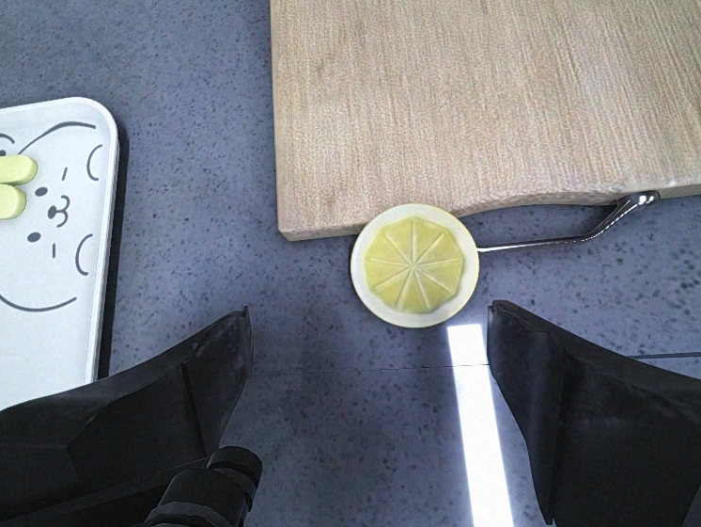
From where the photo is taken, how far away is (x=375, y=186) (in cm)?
16.7

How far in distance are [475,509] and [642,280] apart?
0.125 metres

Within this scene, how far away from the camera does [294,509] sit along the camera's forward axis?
152mm

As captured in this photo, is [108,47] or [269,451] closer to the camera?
[269,451]

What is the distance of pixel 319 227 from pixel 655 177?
150 mm

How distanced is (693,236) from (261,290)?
206mm

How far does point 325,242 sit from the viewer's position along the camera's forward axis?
181 mm

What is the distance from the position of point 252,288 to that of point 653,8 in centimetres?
24.5

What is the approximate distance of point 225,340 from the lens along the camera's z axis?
0.325 feet

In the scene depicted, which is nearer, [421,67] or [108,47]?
[421,67]

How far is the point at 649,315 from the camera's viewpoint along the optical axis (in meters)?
0.157

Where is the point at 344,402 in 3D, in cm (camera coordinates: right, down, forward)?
(-0.3, 6.4, 16.1)

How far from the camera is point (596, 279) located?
16.3cm

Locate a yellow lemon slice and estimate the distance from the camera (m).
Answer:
[441,270], 0.158 m

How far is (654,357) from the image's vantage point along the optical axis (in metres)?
0.153

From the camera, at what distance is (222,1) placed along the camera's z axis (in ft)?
0.756

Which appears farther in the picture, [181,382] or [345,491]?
[345,491]

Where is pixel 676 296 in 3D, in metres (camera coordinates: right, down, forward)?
(0.145, 0.015, 0.157)
